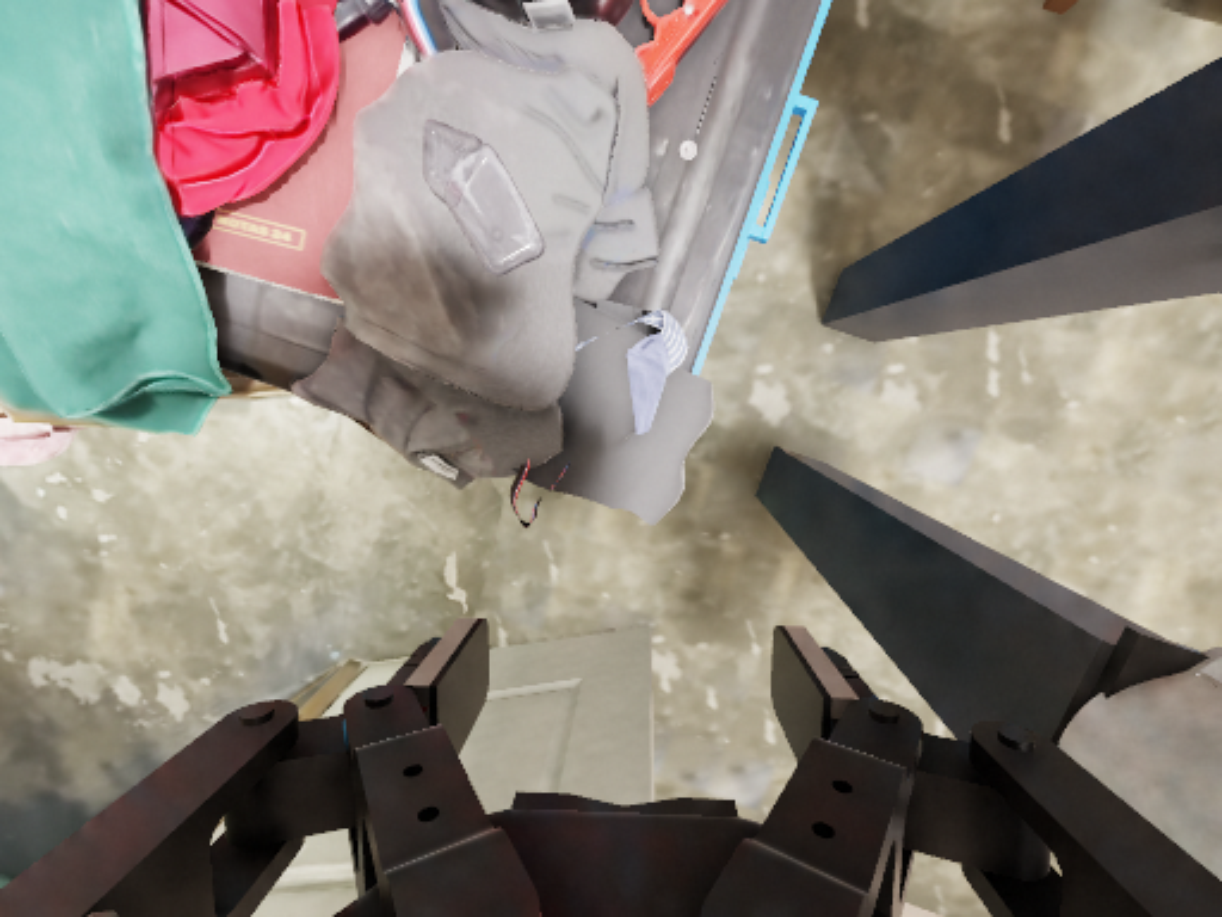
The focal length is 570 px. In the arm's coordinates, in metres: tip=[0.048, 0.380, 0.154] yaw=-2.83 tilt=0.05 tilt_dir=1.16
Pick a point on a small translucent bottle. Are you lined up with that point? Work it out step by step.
Small translucent bottle: pixel (480, 173)
Spot straight below the gripper: (645, 479)
Gap right in the image ≈ -0.085 m
Gap up in the image ≈ 0.172 m
Image right, in the arm's axes = (cos(yaw), sin(yaw)) = (cos(-2.83), sin(-2.83)) = (-0.952, -0.307)
Image up, in the arm's axes = (-sin(yaw), cos(yaw)) = (0.307, -0.952)
Move = gap right × image right + gap up × image up = -0.085 × (-0.952, -0.307) + 0.172 × (0.307, -0.952) = (0.134, -0.138) m
Goal = tip + move = (0.048, 0.380) + (0.134, -0.138) = (0.182, 0.242) m
Length of the move = √(0.134² + (-0.138)²) = 0.192 m
Lined up (within 0.02 m)? 0.192 ≥ 0.02, so no
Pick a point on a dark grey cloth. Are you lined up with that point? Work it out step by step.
Dark grey cloth: pixel (395, 354)
Spot straight below the gripper: (645, 479)
Gap right in the image ≈ -0.143 m
Gap up in the image ≈ 0.082 m
Image right, in the arm's axes = (cos(yaw), sin(yaw)) = (cos(-2.83), sin(-2.83)) = (-0.952, -0.307)
Image up, in the arm's axes = (-sin(yaw), cos(yaw)) = (0.307, -0.952)
Move = gap right × image right + gap up × image up = -0.143 × (-0.952, -0.307) + 0.082 × (0.307, -0.952) = (0.161, -0.034) m
Goal = tip + move = (0.048, 0.380) + (0.161, -0.034) = (0.209, 0.346) m
Length of the move = √(0.161² + (-0.034)²) = 0.165 m
Lined up (within 0.02 m)? 0.165 ≥ 0.02, so no
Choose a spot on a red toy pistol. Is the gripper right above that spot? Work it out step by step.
Red toy pistol: pixel (667, 58)
Spot straight below the gripper: (645, 479)
Gap right in the image ≈ 0.008 m
Gap up in the image ≈ 0.261 m
Image right, in the arm's axes = (cos(yaw), sin(yaw)) = (cos(-2.83), sin(-2.83)) = (-0.952, -0.307)
Image up, in the arm's axes = (-sin(yaw), cos(yaw)) = (0.307, -0.952)
Move = gap right × image right + gap up × image up = 0.008 × (-0.952, -0.307) + 0.261 × (0.307, -0.952) = (0.073, -0.251) m
Goal = tip + move = (0.048, 0.380) + (0.073, -0.251) = (0.121, 0.129) m
Length of the move = √(0.073² + (-0.251)²) = 0.261 m
Lined up (within 0.02 m)? 0.261 ≥ 0.02, so no
